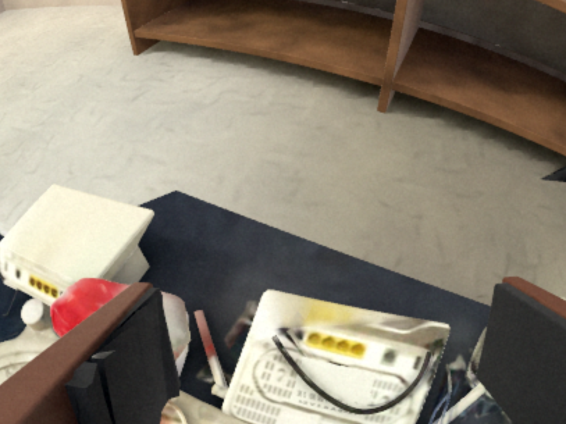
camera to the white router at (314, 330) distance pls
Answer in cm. It's roughly 37.5 centimeters from the lens.
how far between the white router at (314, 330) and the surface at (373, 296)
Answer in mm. I get 137 millimeters.
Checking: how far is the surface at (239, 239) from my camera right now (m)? About 0.538 meters.
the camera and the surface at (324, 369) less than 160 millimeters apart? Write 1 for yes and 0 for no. 0
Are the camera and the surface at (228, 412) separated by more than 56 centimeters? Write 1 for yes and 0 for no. 0
